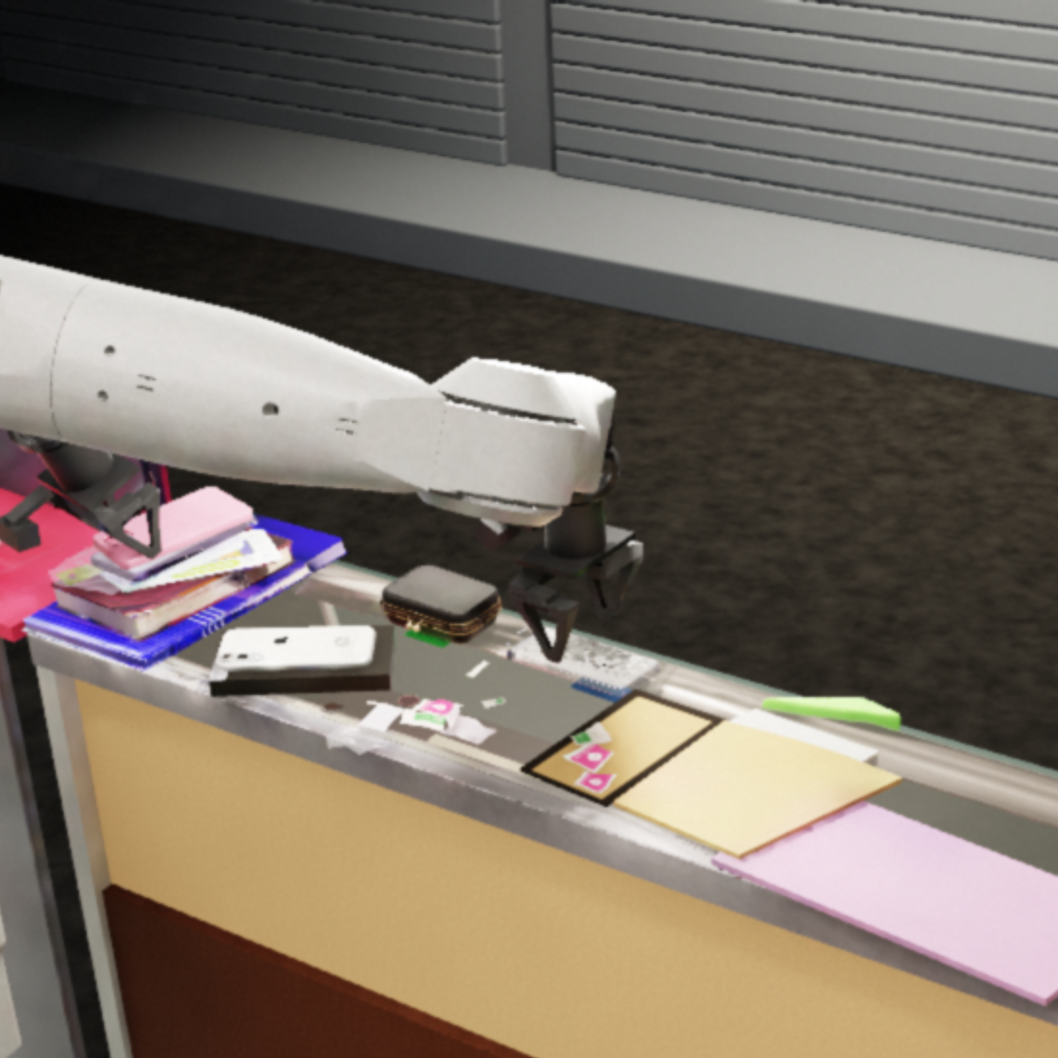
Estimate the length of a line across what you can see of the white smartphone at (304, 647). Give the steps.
True size ≈ 15.0 cm
Edge pixels: (218, 650), (374, 646)
Size in the image = √((374 - 218)² + (650 - 646)²) = 156 px
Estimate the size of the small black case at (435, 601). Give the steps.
True size ≈ 11.6 cm
Edge pixels: (386, 585), (494, 621)
Size in the image = √((494 - 386)² + (621 - 585)²) = 114 px
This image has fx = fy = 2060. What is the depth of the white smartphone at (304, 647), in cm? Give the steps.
Depth = focal length × true size / size in the image = 2060 × 15.0 / 156 = 198.1 cm
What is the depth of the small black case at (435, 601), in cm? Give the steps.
Depth = focal length × true size / size in the image = 2060 × 11.6 / 114 = 209.6 cm
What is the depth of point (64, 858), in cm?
363.2
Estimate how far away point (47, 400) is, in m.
1.382
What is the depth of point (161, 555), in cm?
206.2
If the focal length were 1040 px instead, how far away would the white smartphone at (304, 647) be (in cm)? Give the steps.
Depth = focal length × true size / size in the image = 1040 × 15.0 / 156 = 100.0 cm
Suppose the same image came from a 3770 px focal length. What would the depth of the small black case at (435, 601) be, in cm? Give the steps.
Depth = focal length × true size / size in the image = 3770 × 11.6 / 114 = 383.6 cm
